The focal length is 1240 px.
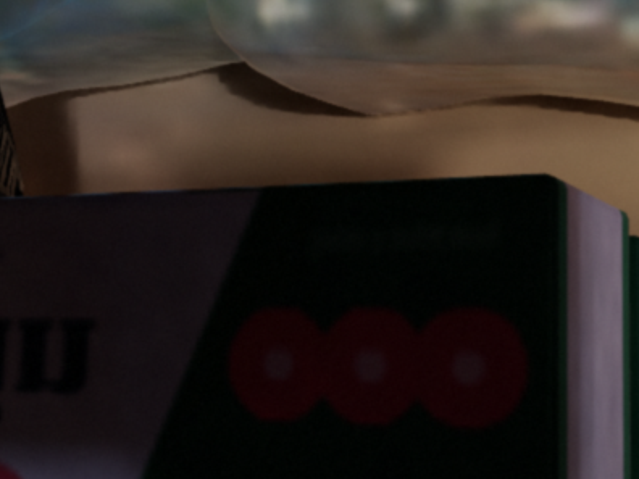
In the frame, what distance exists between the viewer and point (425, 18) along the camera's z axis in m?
0.201

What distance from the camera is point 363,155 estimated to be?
257 mm

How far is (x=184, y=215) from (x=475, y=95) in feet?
0.329

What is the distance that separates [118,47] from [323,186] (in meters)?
0.112

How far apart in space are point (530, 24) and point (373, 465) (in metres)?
0.086

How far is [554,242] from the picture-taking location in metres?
0.134

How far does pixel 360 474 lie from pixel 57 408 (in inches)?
1.68

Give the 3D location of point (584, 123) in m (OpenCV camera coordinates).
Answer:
(0.051, -0.022, 0.237)

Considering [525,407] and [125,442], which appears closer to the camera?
[525,407]

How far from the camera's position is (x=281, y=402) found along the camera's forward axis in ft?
0.478

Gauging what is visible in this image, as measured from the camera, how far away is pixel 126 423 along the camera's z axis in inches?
6.10

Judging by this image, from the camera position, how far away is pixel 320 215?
14.6 cm

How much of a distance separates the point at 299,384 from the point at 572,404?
0.103ft

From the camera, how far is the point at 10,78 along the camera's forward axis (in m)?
0.258

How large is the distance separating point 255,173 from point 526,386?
14.3 centimetres

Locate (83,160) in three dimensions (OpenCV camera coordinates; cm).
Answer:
(-5.4, -1.8, 28.8)

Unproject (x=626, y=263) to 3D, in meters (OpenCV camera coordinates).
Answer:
(0.041, 0.003, 0.164)

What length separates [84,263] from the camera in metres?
0.160

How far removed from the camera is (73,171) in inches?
11.38
